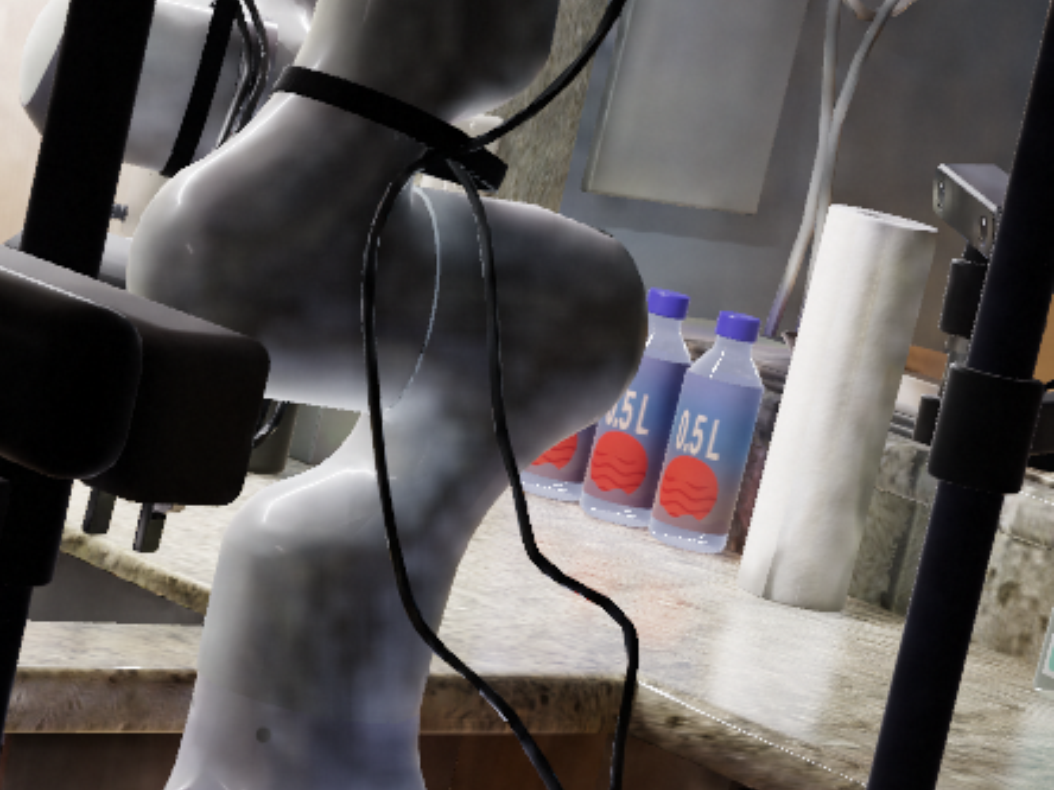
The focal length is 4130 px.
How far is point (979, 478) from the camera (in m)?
2.066
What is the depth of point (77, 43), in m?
1.663
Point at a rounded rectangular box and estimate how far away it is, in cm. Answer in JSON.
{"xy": [164, 413], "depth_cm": 146.7}
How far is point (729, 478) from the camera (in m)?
3.018
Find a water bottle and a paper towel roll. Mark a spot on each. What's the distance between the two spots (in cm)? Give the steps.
Water bottle: pixel (706, 447), depth ≈ 300.8 cm
Paper towel roll: pixel (796, 508), depth ≈ 288.2 cm
Offset in the image plane ≈ 7.0 cm
Depth offset = 300.8 - 288.2 = 12.6 cm
Total distance = √(offset in the image plane² + depth offset²) = √(7.0² + 12.6²) = 14.4 cm
